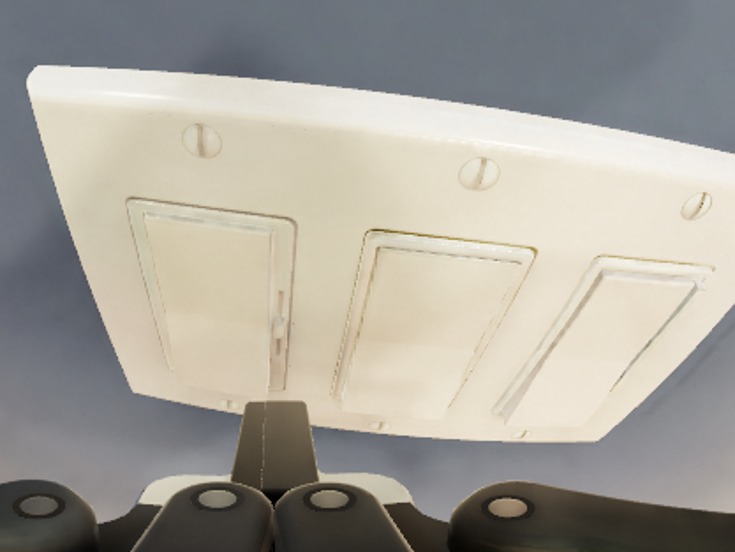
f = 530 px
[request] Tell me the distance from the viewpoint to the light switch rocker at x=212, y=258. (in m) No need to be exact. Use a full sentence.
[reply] Seen from the camera, the light switch rocker at x=212, y=258 lies at a depth of 0.10 meters.
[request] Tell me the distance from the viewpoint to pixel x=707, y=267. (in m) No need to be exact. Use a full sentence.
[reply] Seen from the camera, pixel x=707, y=267 lies at a depth of 0.10 meters.
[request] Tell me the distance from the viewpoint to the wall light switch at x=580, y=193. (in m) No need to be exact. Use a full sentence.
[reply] Seen from the camera, the wall light switch at x=580, y=193 lies at a depth of 0.09 meters.
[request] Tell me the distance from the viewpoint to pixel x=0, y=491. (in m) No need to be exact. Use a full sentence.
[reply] Seen from the camera, pixel x=0, y=491 lies at a depth of 0.04 meters.
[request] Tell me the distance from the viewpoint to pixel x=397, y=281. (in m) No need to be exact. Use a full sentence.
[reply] Seen from the camera, pixel x=397, y=281 lies at a depth of 0.10 meters.
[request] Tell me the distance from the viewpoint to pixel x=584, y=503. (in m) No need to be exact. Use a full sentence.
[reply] Seen from the camera, pixel x=584, y=503 lies at a depth of 0.05 meters.
